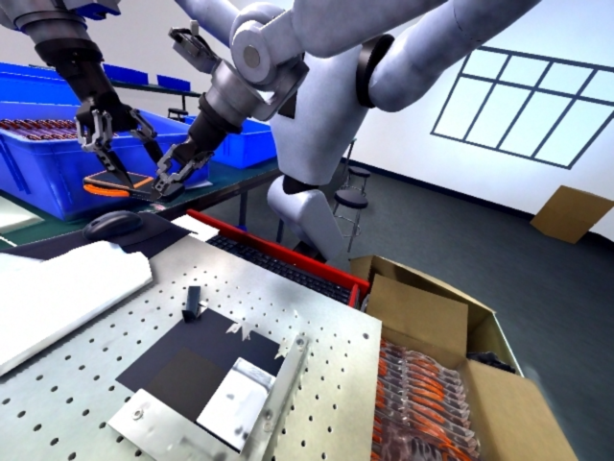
### How far do you reckon the dark flat sheet at (206, 393) is from the spot at (357, 246)?
1: 1.983 m 2: 1.013 m 3: 3.880 m
1

### Determine whether the dark flat sheet at (206, 393) or the red edged keyboard tray at (358, 288) is closer to the camera.
1: the red edged keyboard tray 2: the dark flat sheet
2

### Which one is more distant from the lens: the spot at (52, 225) or the spot at (43, 29)?
1: the spot at (43, 29) 2: the spot at (52, 225)
2

### Does the spot at (486, 386) or the spot at (99, 99) sit farther from the camera?
1: the spot at (486, 386) 2: the spot at (99, 99)
1

### In this image, which is closer: the spot at (357, 246) or the spot at (156, 315)?
1: the spot at (156, 315) 2: the spot at (357, 246)
1

